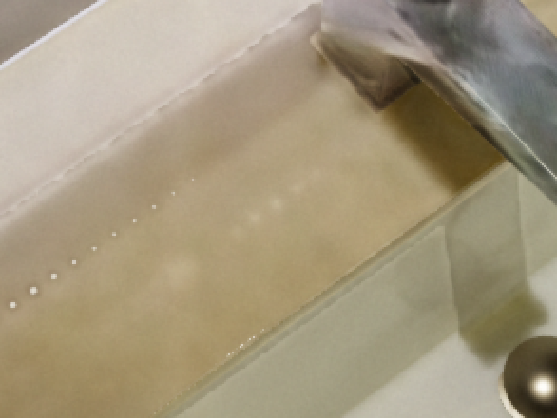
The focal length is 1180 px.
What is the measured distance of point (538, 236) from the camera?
65.9 cm

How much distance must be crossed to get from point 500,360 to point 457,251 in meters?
0.10

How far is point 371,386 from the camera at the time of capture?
0.66 m

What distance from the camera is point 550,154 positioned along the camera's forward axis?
0.46 meters

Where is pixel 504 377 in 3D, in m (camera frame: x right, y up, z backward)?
(0.125, -0.093, -0.665)

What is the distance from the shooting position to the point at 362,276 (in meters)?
0.57

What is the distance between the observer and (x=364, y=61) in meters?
0.55

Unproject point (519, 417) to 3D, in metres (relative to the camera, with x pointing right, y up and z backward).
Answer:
(0.134, -0.115, -0.668)

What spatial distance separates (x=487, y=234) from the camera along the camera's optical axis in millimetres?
622

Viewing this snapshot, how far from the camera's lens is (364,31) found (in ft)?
1.72

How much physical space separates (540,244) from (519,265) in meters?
0.02

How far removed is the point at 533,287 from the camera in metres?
0.69

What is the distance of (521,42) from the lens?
0.48 m

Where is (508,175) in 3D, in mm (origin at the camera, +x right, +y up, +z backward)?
(115, 17, -596)
